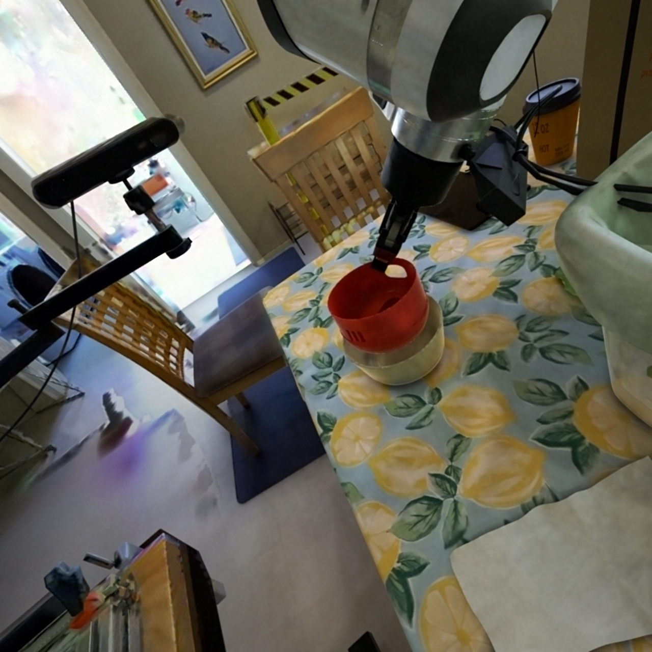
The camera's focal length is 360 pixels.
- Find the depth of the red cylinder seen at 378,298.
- 52.0 cm
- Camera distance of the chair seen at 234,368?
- 124.7 cm
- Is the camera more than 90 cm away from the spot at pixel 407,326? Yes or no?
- No
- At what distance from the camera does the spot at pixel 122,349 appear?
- 107.9 cm
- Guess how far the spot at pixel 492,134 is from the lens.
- 36.9 cm
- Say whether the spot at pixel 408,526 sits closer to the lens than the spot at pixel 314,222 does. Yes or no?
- Yes
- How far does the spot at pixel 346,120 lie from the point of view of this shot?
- 114.3 cm
